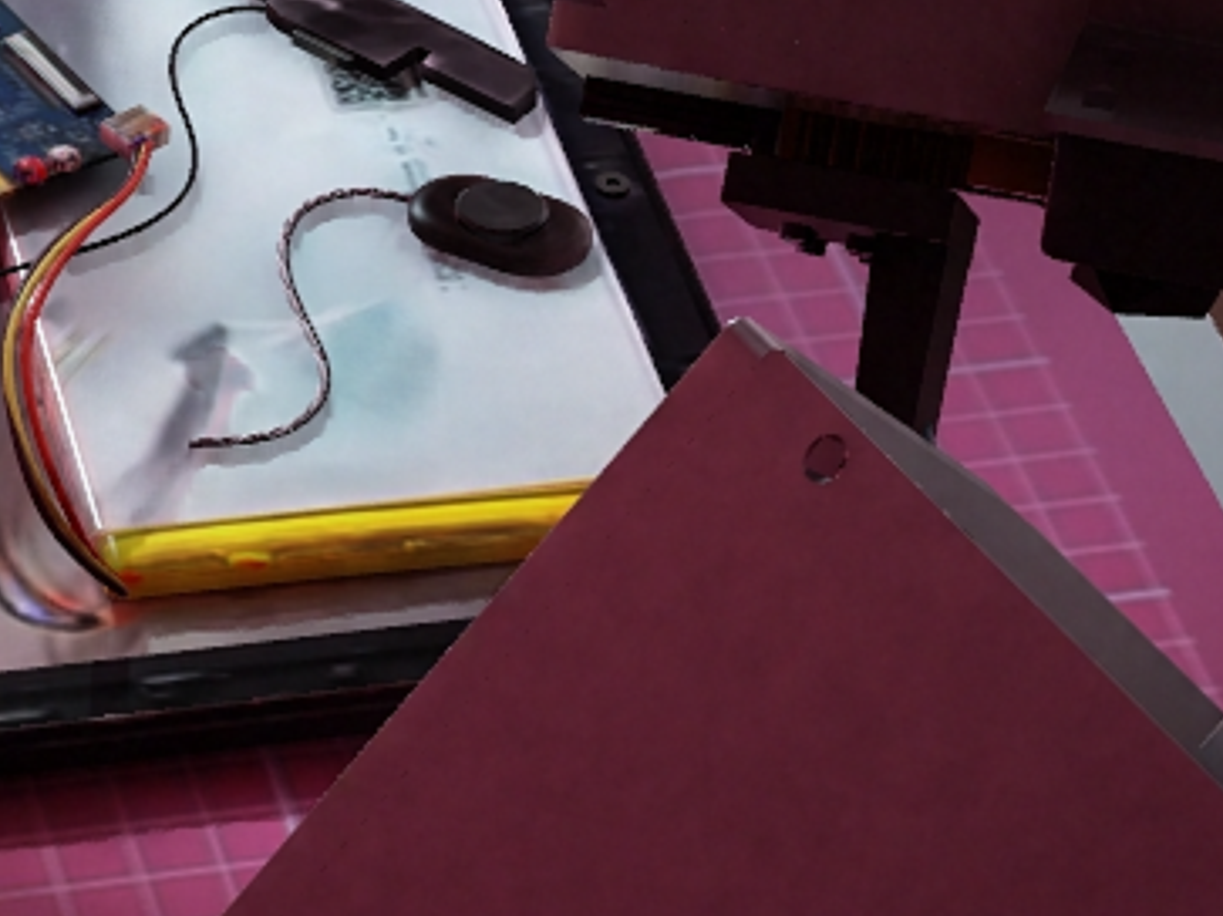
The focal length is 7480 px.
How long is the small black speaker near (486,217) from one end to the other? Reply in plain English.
That's around 2.6 centimetres.

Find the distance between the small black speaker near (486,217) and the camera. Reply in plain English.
It's roughly 100.3 centimetres from the lens.

